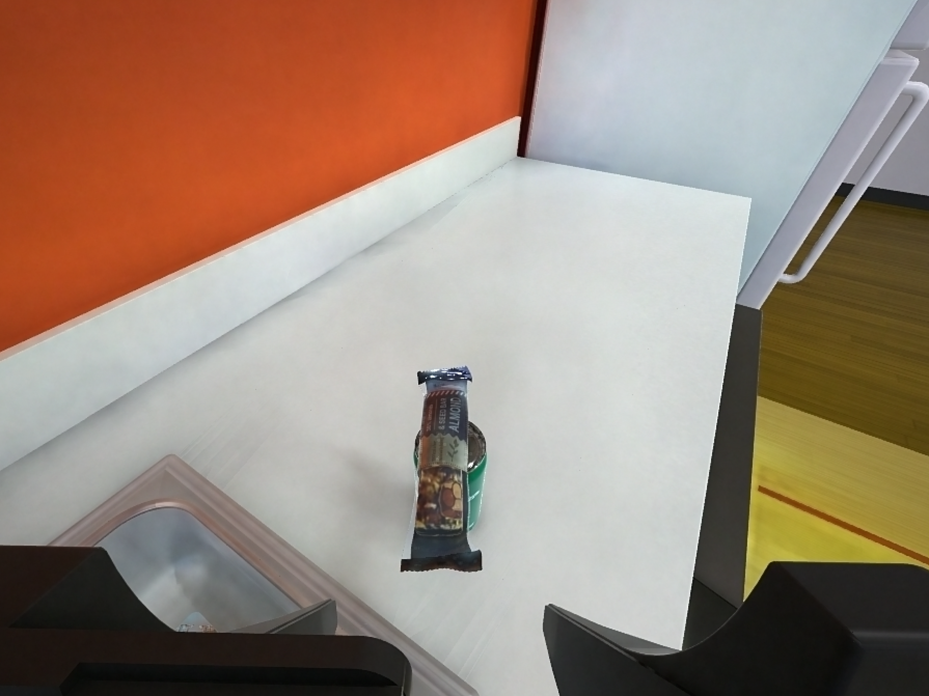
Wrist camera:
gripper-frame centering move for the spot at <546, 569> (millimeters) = right 85 / down 141
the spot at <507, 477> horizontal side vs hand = right
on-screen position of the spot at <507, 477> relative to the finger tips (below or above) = above
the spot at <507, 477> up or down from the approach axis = down
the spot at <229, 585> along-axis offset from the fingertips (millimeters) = 209
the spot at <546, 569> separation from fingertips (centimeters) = 23
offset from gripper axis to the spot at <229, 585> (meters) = left 0.22 / down 0.23
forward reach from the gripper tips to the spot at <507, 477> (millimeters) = 232
